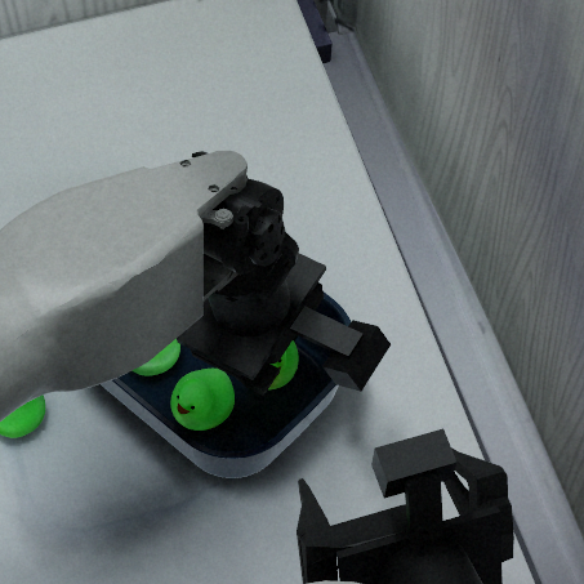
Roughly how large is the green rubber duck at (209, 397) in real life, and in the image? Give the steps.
Real size ≈ 5.0 cm
Edges: (171, 407), (234, 391)
Apparent size = √((234 - 171)² + (407 - 391)²) = 65 px
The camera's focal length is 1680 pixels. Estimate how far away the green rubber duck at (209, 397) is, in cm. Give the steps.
Distance from the camera = focal length × real size / apparent size = 1680 × 5.0 / 65 = 129.2 cm
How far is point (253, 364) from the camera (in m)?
1.188
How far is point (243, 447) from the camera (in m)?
1.295
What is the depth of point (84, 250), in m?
1.015
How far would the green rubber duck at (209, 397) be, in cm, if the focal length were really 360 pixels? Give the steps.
Distance from the camera = focal length × real size / apparent size = 360 × 5.0 / 65 = 27.7 cm
